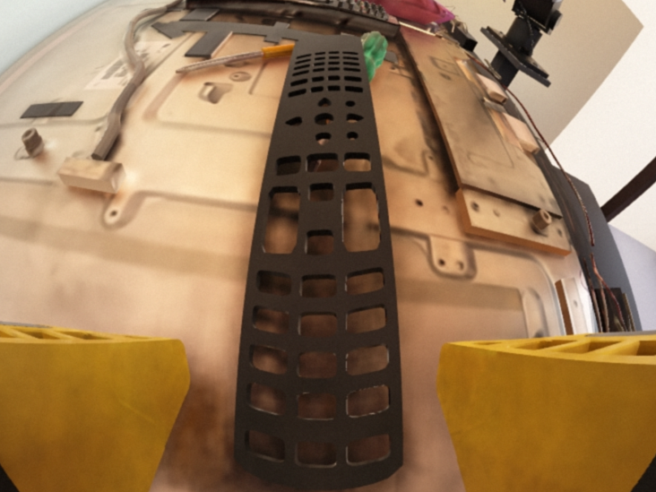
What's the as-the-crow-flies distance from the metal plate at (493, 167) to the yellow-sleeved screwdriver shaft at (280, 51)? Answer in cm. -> Around 17.3cm.
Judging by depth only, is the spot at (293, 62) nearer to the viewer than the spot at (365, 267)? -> No.
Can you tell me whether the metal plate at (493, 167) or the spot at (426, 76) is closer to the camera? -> The metal plate at (493, 167).
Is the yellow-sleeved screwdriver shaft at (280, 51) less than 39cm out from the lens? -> Yes.
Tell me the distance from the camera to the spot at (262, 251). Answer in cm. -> Around 10.3cm.
